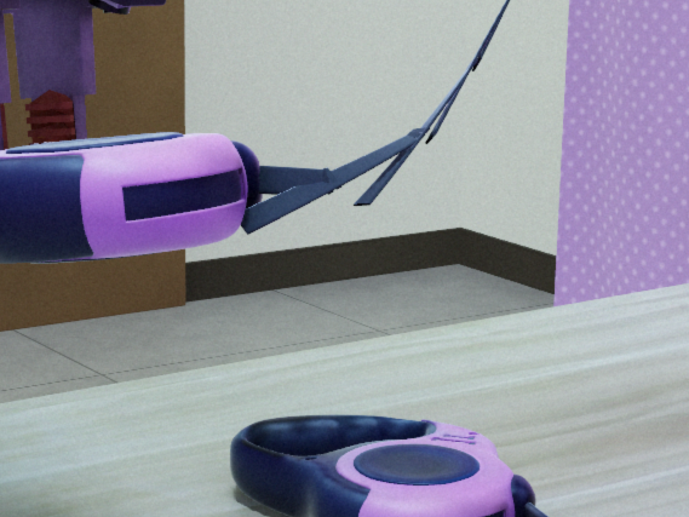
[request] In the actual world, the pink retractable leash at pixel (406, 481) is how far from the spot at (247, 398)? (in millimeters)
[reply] 220 millimeters.
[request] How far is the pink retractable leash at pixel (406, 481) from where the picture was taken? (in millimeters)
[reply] 766 millimeters.
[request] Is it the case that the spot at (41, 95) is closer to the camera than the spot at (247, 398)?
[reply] Yes.
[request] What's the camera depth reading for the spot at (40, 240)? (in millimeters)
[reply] 530 millimeters.
